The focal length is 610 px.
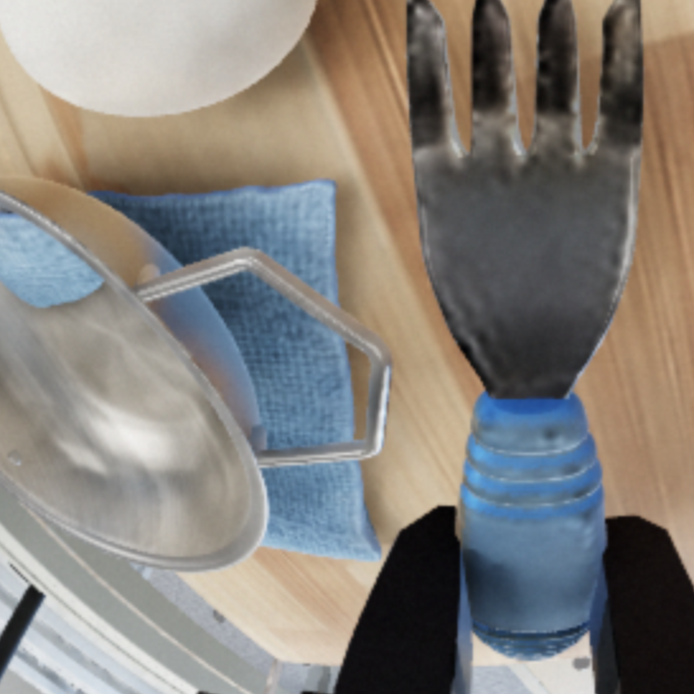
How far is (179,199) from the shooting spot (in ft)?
0.356

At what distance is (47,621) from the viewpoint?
0.460m

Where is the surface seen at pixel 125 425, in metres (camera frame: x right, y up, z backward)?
(-0.058, -0.022, -0.153)

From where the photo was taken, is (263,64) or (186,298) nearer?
(263,64)

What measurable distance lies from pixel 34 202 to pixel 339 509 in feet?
0.327

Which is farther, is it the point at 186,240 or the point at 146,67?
the point at 186,240

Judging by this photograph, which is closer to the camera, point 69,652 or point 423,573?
point 423,573

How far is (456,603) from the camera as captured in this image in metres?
0.082

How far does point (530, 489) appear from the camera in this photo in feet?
0.261

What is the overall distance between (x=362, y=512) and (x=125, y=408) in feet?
0.209

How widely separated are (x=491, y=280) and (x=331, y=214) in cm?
4.0

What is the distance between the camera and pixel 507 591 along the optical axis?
9.3 cm

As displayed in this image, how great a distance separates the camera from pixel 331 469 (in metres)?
0.144

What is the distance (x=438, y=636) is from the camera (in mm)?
78

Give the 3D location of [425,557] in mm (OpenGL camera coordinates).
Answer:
(10, -33, -90)

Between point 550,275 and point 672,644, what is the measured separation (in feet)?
0.181

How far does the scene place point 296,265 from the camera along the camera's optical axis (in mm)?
110
